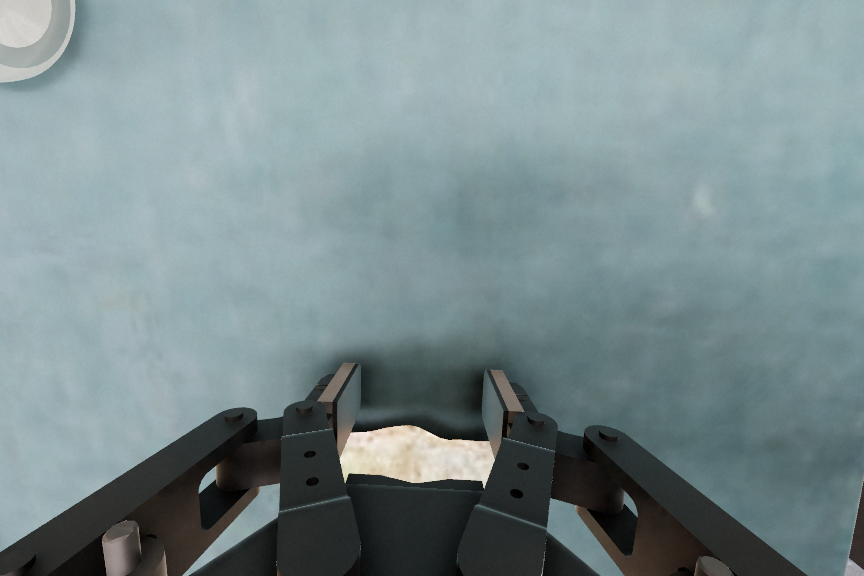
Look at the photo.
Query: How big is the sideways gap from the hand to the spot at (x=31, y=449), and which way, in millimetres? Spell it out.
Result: Left by one hundred eighty-two millimetres
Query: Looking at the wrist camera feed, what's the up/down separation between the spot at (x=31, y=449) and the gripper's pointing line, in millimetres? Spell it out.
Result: Down by thirty-five millimetres
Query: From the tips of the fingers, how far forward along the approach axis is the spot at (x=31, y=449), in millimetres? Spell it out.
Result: Five millimetres
